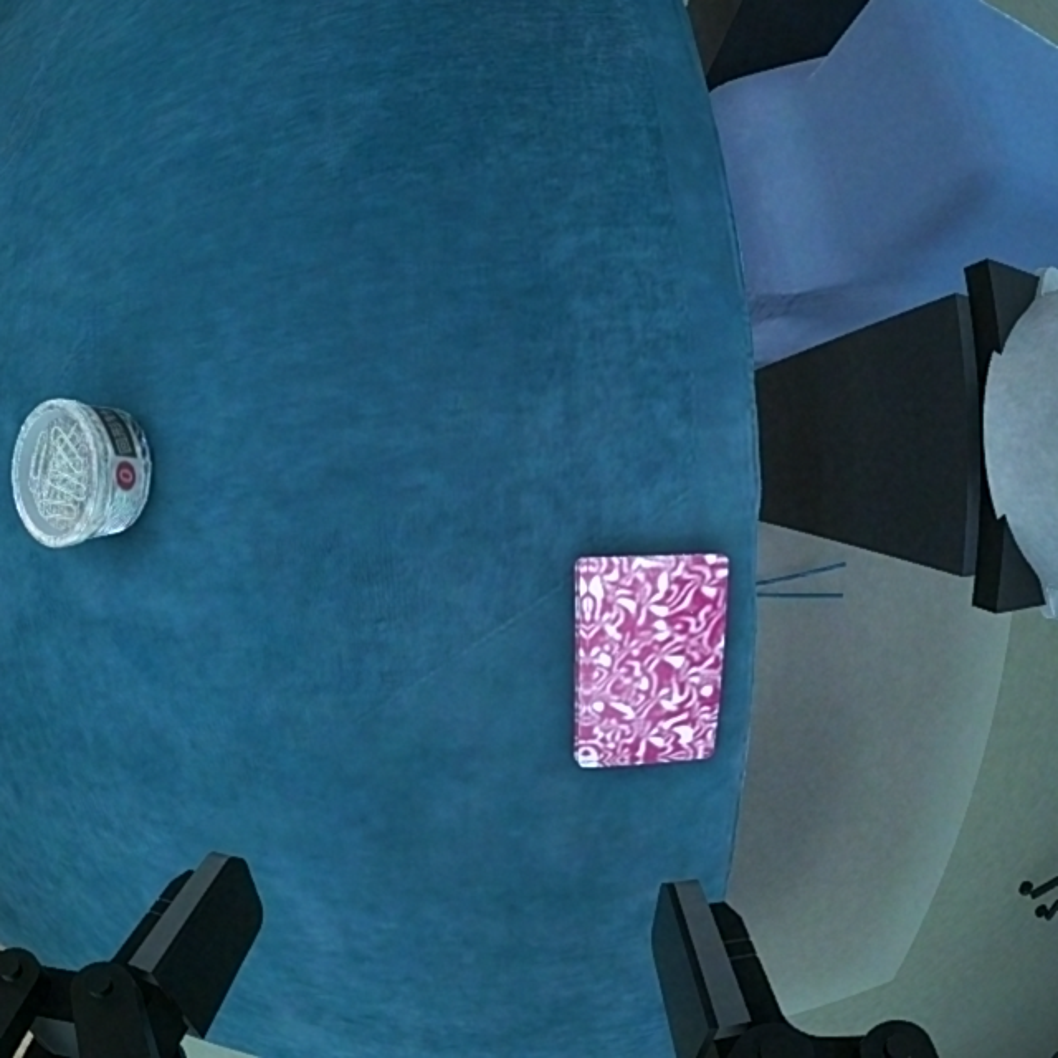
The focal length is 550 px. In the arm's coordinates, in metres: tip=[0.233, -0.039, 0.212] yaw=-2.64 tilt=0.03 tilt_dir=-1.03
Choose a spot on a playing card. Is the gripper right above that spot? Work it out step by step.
Playing card: pixel (671, 630)
Spot straight below the gripper: (487, 685)
Error right in the image ~ 0.071 m
Error up in the image ~ 0.025 m
Image right, in the arm's axes = (cos(yaw), sin(yaw)) = (cos(-2.64), sin(-2.64)) = (-0.877, -0.481)
Image up, in the arm's axes = (-sin(yaw), cos(yaw)) = (0.481, -0.877)
Move = error right * image right + error up * image up = 0.071 * (-0.877, -0.481) + 0.025 * (0.481, -0.877) = (-0.050, -0.056) m
New position = tip + move = (0.233, -0.039) + (-0.050, -0.056) = (0.183, -0.095) m
Length of the move = sqrt((-0.050)**2 + (-0.056)**2) = 0.075 m
Lined up (within 0.02 m)? 0.075 >= 0.02, so no
